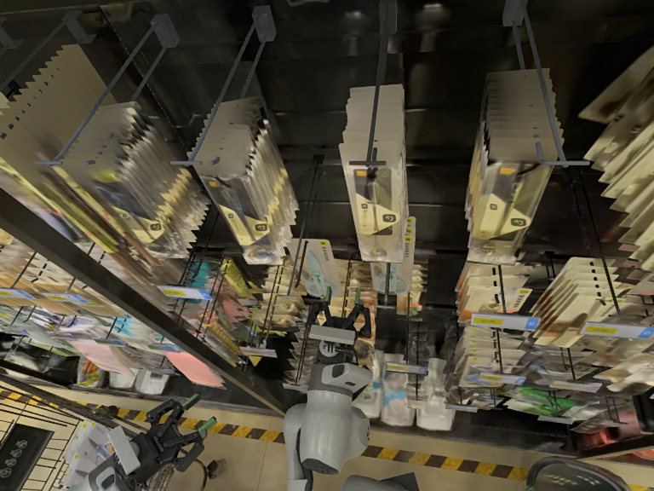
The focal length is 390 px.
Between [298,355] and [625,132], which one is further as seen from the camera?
[298,355]

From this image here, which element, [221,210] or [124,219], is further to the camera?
[124,219]

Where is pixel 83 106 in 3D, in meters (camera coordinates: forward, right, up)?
(0.682, -0.421, 0.239)

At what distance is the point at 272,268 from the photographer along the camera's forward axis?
3.977ft

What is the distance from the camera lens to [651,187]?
57.6 cm

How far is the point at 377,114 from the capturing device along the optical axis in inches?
19.03

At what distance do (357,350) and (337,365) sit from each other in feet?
1.504

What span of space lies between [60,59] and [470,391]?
4.544 ft

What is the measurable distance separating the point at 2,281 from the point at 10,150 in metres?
0.678

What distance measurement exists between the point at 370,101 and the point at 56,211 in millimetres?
660

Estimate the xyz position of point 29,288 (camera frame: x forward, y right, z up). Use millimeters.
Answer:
(1064, -804, -116)

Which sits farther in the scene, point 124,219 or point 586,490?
point 586,490

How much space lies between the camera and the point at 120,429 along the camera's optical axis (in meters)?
0.705

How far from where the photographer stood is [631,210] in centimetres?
62.5

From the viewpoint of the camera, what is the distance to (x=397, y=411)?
1.755m

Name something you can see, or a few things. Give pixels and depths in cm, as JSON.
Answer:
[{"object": "hanging narrow packets", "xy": [264, 204], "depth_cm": 57.9}, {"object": "hanging flat packets", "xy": [126, 193], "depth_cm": 57.4}]

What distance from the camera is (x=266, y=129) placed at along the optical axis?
584 mm

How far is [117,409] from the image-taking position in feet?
6.726
